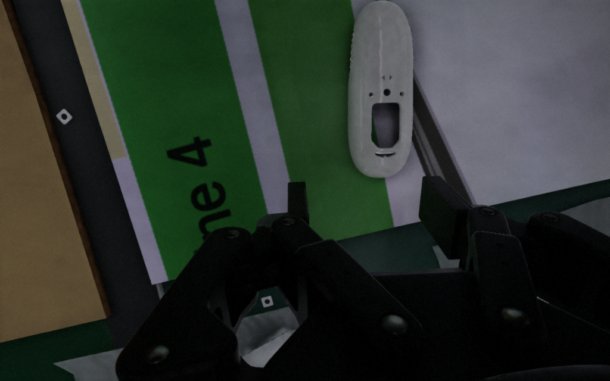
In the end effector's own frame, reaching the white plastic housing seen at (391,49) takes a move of 2.0cm to the right, 6.4cm up and 4.5cm forward.
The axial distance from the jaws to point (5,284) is 2.8cm.
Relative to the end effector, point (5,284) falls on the left.
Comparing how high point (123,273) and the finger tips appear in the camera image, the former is lower.
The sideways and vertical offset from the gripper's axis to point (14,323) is 20.9cm to the left and 9.5cm down.
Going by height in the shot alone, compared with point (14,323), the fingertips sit higher.
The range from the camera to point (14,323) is 22.4cm.
